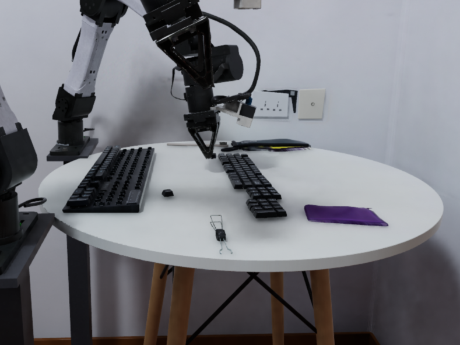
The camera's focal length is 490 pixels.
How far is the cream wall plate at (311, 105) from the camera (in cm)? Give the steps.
Actual size ≈ 8.8 cm
Edges: (311, 89), (311, 118)
Size in the image = 118 - 89 = 29 px
Distance = focal length * actual size / size in the image = 490 * 8.8 / 29 = 148.7 cm
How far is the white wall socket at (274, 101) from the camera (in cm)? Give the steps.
Actual size ≈ 7.8 cm
Edges: (274, 90), (274, 116)
Size in the image = 116 - 90 = 26 px
Distance = focal length * actual size / size in the image = 490 * 7.8 / 26 = 147.0 cm
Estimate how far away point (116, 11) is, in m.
1.133
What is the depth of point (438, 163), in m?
1.238
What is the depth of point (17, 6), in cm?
134.1
